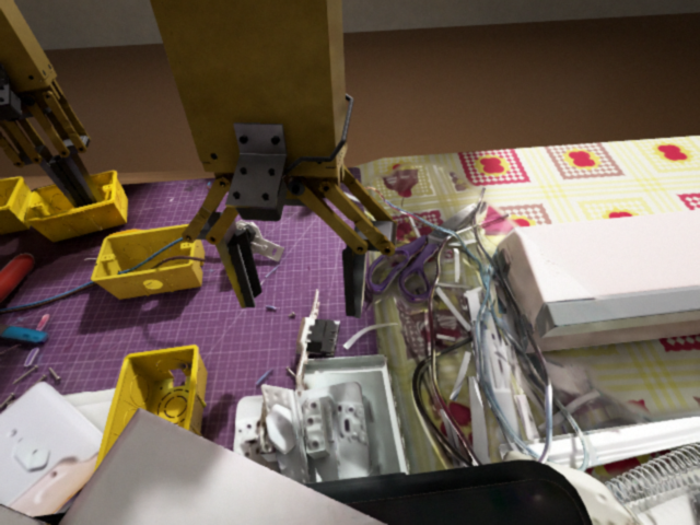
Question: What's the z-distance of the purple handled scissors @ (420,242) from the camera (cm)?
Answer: 45.3 centimeters

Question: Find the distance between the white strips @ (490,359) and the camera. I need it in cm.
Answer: 36.5 centimeters

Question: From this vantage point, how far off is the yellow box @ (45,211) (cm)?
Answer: 49.5 centimeters

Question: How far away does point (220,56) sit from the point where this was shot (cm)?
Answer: 18.9 centimeters

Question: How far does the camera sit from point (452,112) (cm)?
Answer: 201.3 centimeters

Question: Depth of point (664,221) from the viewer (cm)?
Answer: 38.0 centimeters

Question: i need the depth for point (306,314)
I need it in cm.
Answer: 41.3 centimeters

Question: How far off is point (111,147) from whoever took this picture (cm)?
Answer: 199.7 centimeters

